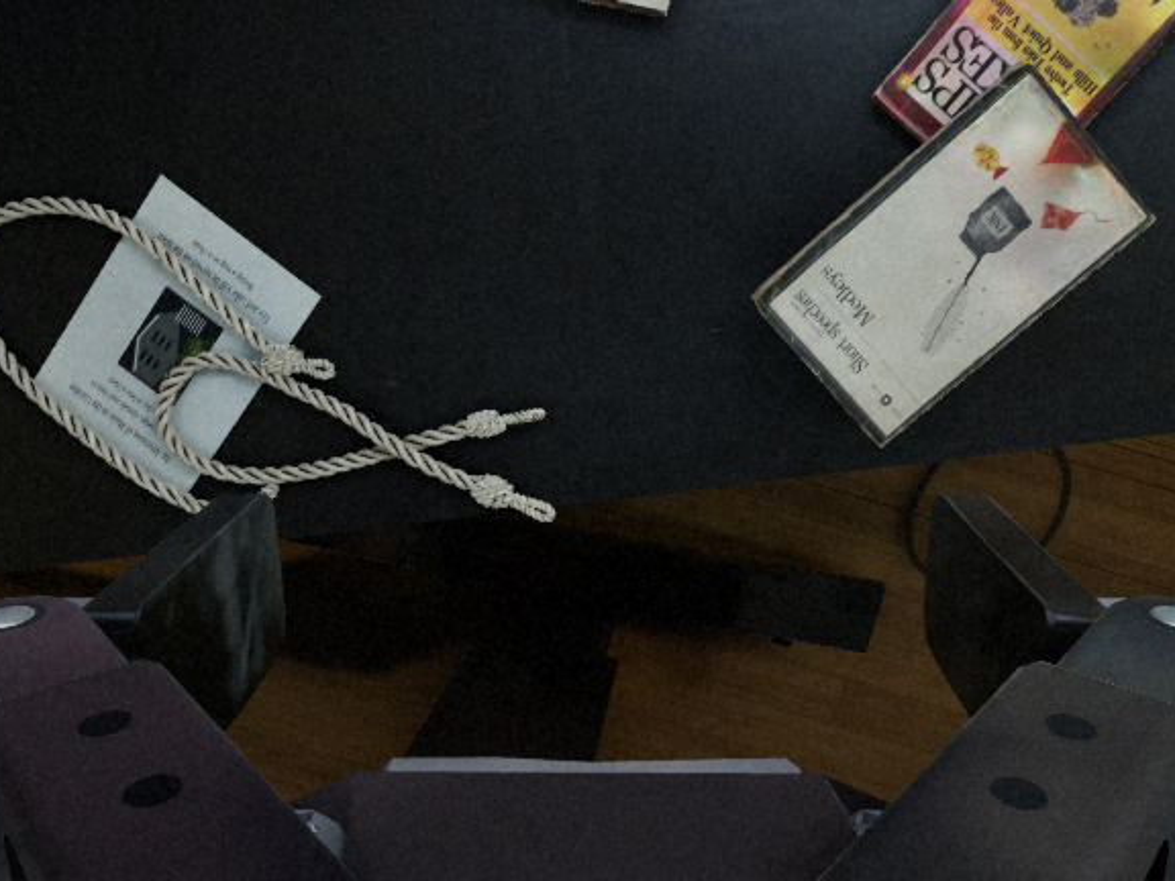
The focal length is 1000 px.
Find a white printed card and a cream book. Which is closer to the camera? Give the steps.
White printed card: pixel (119, 315), depth ≈ 66.6 cm
Cream book: pixel (882, 329), depth ≈ 52.4 cm
Depths: 52.4 < 66.6
Closer to the camera: cream book
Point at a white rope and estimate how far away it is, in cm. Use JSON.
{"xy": [502, 494], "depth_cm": 65.0}
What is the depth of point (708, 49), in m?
0.599
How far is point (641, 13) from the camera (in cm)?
59.8
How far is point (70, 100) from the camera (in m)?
0.643
